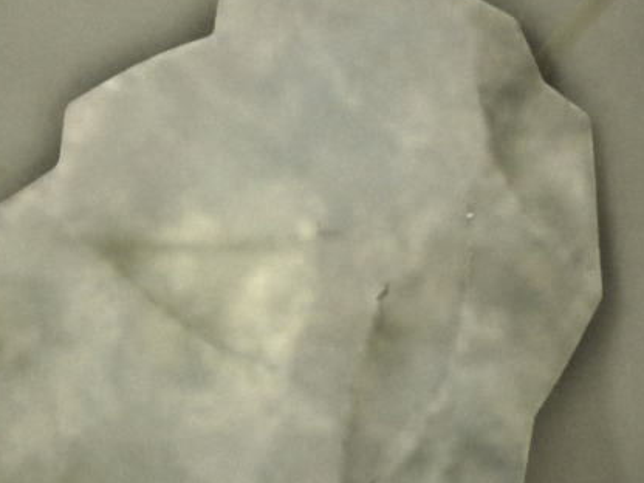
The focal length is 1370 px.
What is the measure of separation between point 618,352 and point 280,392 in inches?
2.29

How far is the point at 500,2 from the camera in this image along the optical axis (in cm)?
20.6

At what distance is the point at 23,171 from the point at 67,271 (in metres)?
0.018

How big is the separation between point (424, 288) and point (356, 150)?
0.022 m

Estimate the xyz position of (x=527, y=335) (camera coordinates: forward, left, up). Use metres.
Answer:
(0.199, -0.029, -0.013)

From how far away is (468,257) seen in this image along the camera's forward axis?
0.193m

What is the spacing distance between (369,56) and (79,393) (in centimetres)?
6.5

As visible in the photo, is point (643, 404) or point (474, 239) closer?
point (474, 239)

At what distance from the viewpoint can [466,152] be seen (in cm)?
19.7

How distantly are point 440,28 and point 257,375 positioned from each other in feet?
0.185

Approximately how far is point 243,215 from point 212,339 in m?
0.019

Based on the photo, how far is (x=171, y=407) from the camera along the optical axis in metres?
0.195

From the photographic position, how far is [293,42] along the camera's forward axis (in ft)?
0.653

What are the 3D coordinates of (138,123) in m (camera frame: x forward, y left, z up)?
(0.196, 0.026, 0.017)

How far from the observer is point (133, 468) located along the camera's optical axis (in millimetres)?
199

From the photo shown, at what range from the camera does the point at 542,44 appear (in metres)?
0.207

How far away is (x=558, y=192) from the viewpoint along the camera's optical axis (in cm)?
20.4

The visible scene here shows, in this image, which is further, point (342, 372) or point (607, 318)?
point (607, 318)

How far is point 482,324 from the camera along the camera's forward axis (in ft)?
0.641

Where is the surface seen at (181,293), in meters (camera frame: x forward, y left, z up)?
(0.198, 0.020, -0.008)
